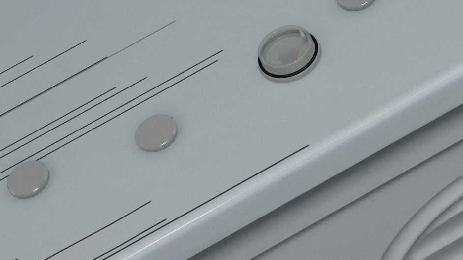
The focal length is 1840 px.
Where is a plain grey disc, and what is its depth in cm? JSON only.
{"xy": [24, 178], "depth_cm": 82.5}
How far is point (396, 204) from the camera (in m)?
0.876
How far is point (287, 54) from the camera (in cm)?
82.7
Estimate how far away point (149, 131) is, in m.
0.821
